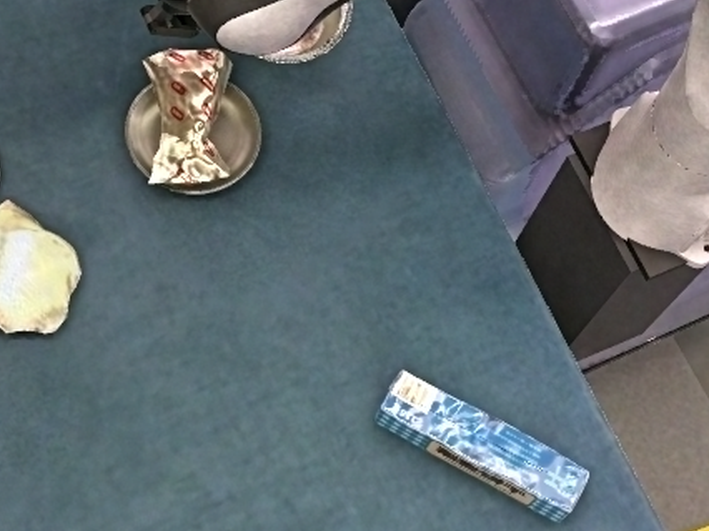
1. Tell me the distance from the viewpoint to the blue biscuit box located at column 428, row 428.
1.36 m
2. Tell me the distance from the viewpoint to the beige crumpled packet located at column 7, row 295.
1.38 m
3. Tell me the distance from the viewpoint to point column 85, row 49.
1.52 m
